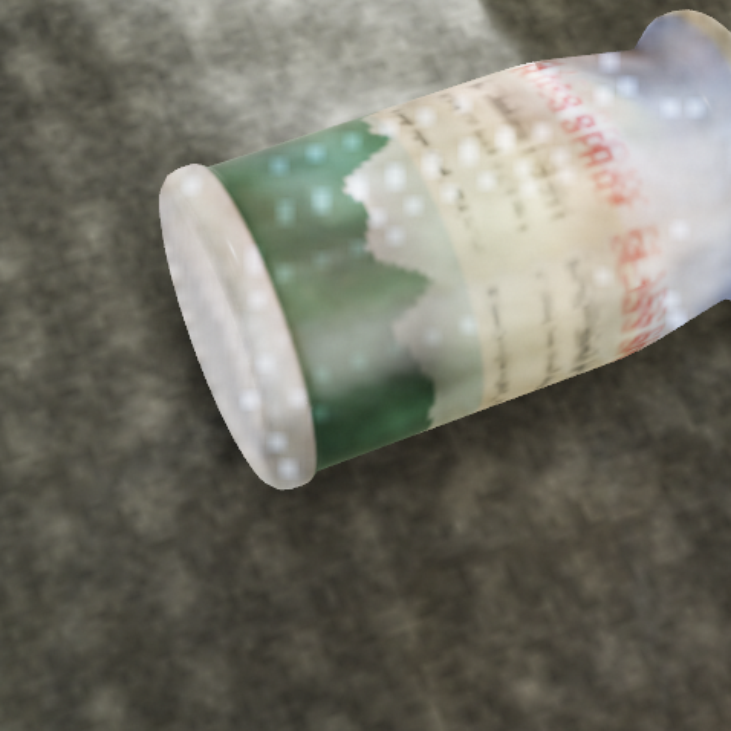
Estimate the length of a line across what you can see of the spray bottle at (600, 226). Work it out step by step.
Real span ≈ 7.9 cm
Endpoints: (547, 59), (639, 349)
Apparent span = √((639 - 547)² + (349 - 59)²) = 304 px
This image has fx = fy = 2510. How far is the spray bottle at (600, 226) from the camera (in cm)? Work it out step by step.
Distance from the camera = focal length · real span / apparent span = 2510 · 7.9 / 304 = 65.2 cm
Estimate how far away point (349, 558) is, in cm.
65.6
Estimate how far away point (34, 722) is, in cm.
62.6
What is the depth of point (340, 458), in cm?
63.2
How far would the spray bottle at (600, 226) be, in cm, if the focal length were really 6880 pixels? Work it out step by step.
Distance from the camera = focal length · real span / apparent span = 6880 · 7.9 / 304 = 178.8 cm
